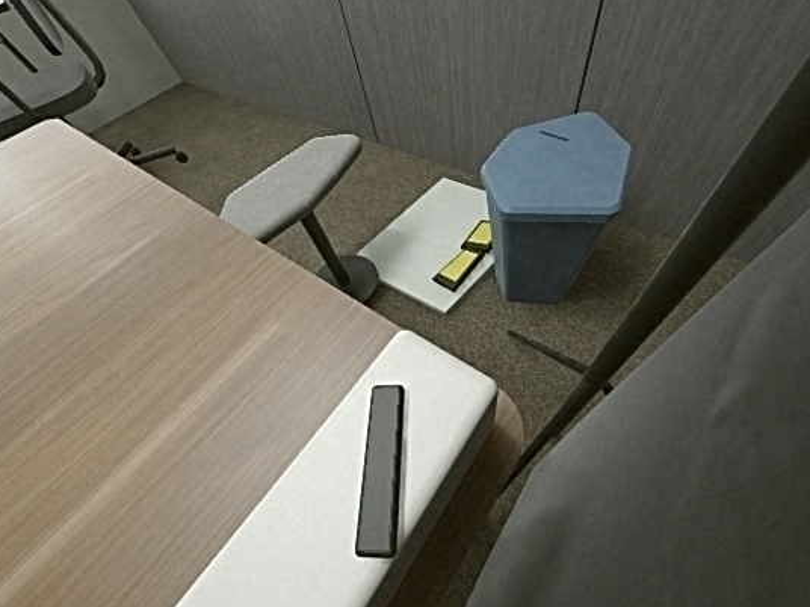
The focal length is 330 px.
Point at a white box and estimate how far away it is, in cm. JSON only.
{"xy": [389, 467], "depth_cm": 10.3}
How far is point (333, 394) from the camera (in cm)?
18.2
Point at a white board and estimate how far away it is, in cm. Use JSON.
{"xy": [442, 246], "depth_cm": 119.5}
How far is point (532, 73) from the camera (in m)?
0.992
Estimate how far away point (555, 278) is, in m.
0.906
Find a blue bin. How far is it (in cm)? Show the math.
Pixel: (544, 178)
Edge pixels: (485, 164), (599, 237)
Size in the image = √((599 - 485)² + (237 - 164)²) = 135 px
True size ≈ 30.7 cm
Distance = focal length × true size / size in the image = 330 × 30.7 / 135 = 75.0 cm
